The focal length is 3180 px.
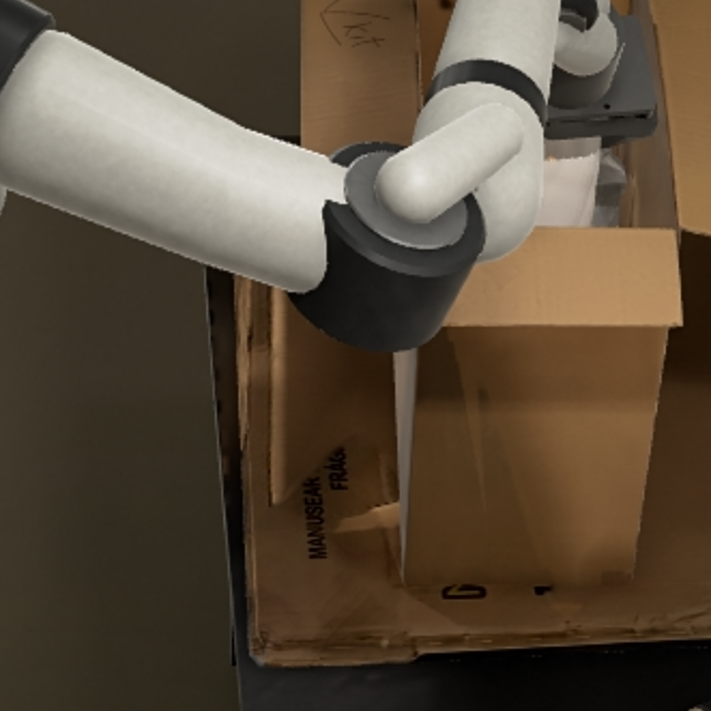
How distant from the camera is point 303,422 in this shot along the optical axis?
2.251 meters

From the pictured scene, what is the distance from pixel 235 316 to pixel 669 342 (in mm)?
319

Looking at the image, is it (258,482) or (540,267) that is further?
(258,482)

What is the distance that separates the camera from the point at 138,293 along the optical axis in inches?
127.73

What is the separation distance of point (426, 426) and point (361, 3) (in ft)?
0.921

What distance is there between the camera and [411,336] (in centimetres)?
154.9

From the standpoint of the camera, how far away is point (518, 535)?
210.9cm

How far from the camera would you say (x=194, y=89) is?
3.480 meters

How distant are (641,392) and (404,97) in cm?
23.9

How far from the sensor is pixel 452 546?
2115 millimetres

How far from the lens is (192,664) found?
9.489 ft

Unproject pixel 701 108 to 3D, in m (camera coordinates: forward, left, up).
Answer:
(2.015, -0.219, 0.157)

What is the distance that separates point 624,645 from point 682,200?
0.337 m

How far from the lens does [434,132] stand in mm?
1557

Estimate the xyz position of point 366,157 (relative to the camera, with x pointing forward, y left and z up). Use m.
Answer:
(1.544, -0.005, 0.096)

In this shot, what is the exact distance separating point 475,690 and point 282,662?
0.129 meters

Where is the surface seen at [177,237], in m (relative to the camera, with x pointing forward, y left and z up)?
(1.522, 0.085, 0.056)

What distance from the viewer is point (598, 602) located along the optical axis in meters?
2.136

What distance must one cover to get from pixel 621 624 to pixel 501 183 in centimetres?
61.7

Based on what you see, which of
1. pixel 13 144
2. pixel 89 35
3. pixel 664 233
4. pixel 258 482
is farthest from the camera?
pixel 89 35

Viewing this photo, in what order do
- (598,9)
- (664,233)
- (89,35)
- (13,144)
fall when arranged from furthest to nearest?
(89,35) → (664,233) → (598,9) → (13,144)

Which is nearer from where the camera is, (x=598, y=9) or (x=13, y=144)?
(x=13, y=144)
